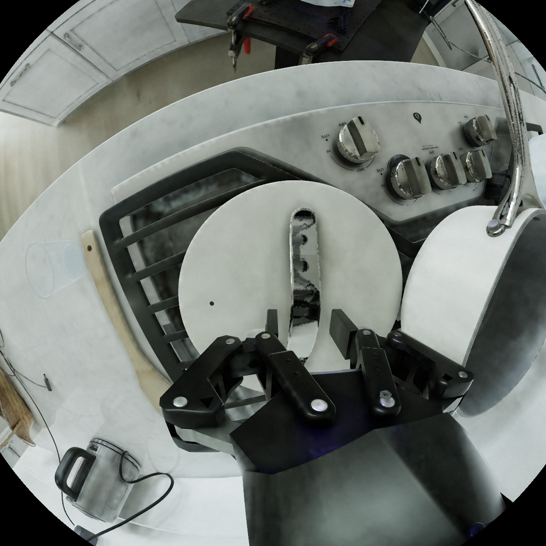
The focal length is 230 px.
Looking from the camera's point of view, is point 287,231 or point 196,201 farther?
point 196,201

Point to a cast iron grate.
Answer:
(145, 311)

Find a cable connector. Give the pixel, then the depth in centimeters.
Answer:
(48,386), 27.9 centimeters

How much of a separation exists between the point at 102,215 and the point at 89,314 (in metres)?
0.16

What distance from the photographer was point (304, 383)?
0.256 feet

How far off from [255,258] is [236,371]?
0.09m

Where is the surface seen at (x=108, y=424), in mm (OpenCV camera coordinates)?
(-334, 310, 309)

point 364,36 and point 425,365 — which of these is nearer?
point 425,365

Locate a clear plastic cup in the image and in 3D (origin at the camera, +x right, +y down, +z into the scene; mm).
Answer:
(64, 268), at (-244, -4, 190)

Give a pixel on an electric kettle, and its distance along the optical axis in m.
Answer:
(104, 458), 0.283 m

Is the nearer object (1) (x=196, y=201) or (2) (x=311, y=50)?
(1) (x=196, y=201)

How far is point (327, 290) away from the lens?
0.18 meters

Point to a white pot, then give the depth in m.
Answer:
[507, 295], 0.190 m

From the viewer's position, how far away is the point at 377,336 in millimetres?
129

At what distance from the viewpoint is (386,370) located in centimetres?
8.3

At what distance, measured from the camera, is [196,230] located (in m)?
0.25

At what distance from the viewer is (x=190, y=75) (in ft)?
2.98

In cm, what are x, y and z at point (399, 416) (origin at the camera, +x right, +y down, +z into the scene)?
(4.5, 5.2, 6.3)

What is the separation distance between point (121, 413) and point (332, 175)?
49.7cm

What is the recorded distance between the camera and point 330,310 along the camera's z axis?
18.9cm

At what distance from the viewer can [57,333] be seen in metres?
0.26

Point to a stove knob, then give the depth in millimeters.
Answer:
(485, 130), 166 millimeters

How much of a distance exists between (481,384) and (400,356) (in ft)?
0.60
